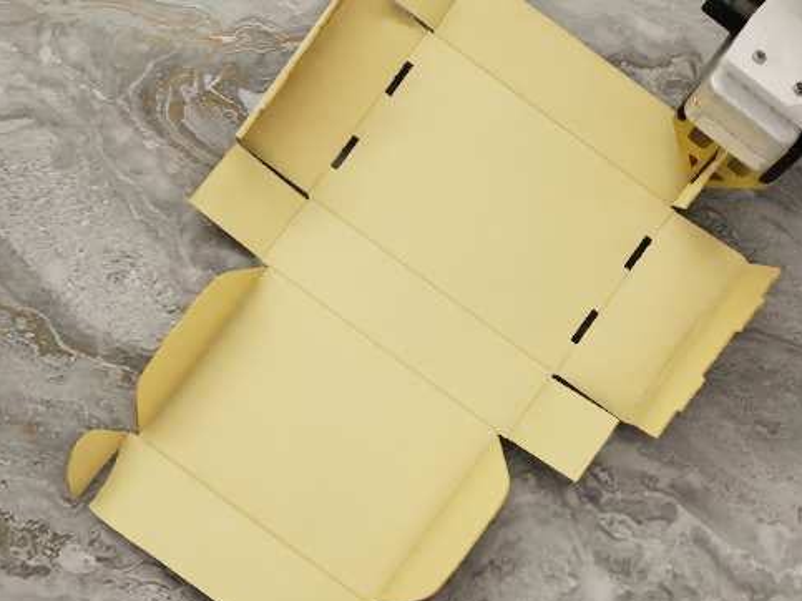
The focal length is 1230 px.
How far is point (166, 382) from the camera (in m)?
0.576
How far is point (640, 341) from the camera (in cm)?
60.0
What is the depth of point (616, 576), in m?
0.607
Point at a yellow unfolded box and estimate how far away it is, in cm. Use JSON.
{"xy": [374, 362], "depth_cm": 59.6}
